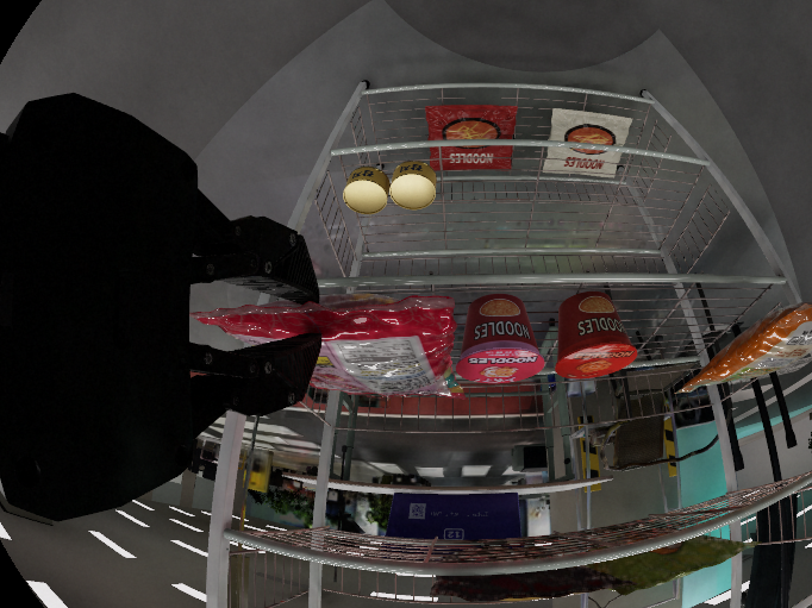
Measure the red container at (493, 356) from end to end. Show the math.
Actual size ~ 7.3 cm
Endpoints: (463, 338), (534, 338)
Size in pixels = 534 - 463 = 71 px
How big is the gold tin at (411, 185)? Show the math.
Actual size ~ 7.2 cm
Endpoints: (390, 185), (435, 185)
Size in pixels = 435 - 390 = 45 px
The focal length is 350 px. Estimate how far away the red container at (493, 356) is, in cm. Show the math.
Distance = focal length * actual size / size in pixels = 350 * 7.3 / 71 = 36.0 cm
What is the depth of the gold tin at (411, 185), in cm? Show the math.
Distance = focal length * actual size / size in pixels = 350 * 7.2 / 45 = 56.0 cm
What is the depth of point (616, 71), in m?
0.617
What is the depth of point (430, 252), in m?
0.699
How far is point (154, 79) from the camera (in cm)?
56.6
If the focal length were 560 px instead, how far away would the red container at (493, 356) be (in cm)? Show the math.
Distance = focal length * actual size / size in pixels = 560 * 7.3 / 71 = 57.6 cm
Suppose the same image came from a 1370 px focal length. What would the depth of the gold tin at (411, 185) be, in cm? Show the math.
Distance = focal length * actual size / size in pixels = 1370 * 7.2 / 45 = 219.2 cm
